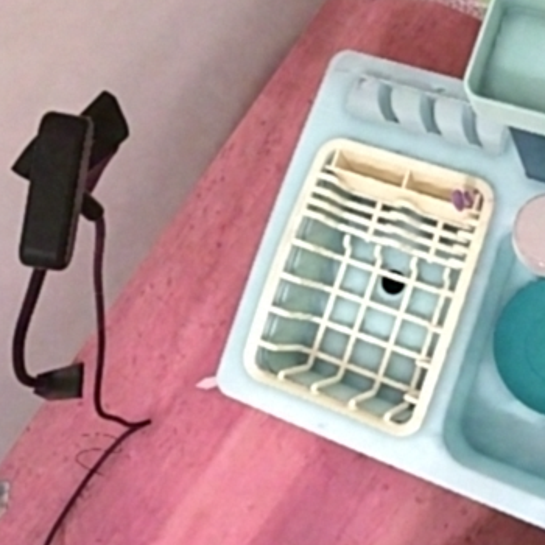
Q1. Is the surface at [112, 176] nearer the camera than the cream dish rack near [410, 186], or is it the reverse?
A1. The cream dish rack near [410, 186]

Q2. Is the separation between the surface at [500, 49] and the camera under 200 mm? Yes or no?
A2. No

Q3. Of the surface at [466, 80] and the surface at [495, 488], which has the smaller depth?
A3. The surface at [466, 80]

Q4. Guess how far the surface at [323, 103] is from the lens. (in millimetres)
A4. 618 mm

